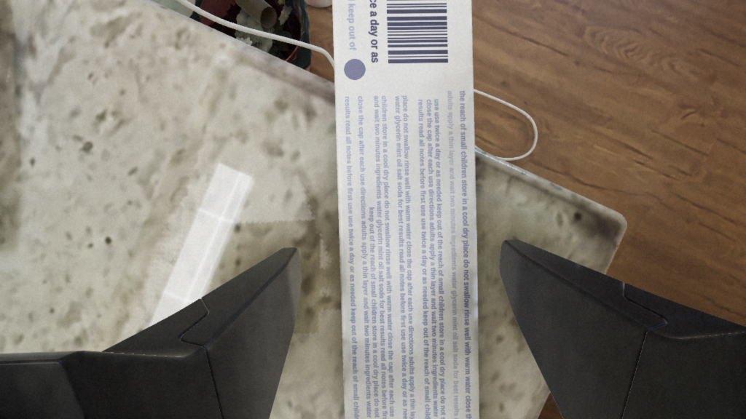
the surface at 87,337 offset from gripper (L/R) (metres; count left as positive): 0.100
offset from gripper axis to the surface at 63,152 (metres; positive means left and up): [0.105, 0.025]
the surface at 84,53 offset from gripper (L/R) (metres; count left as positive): 0.097
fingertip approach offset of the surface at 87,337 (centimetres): 0.6
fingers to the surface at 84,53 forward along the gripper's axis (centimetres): 3.6
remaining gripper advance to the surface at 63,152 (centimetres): 2.6
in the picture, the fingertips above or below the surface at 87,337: above
